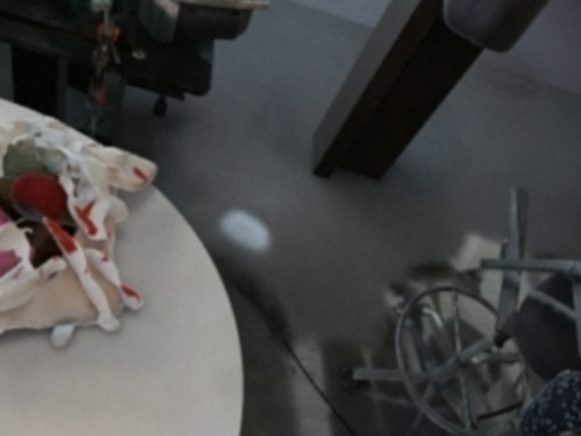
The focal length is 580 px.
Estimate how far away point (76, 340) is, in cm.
88.6
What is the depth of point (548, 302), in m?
1.470
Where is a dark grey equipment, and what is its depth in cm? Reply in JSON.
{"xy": [190, 0], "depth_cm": 107.6}
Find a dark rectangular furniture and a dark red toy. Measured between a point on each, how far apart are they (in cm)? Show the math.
Dark rectangular furniture: at (358, 126), depth ≈ 203.8 cm
Dark red toy: at (26, 196), depth ≈ 81.6 cm
Difference across the image ≈ 60.4 cm
Depth difference = 203.8 - 81.6 = 122.2 cm
Distance = √(difference across the image² + depth difference²) = √(60.4² + 122.2²) = 136.3 cm
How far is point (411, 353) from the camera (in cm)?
209.7
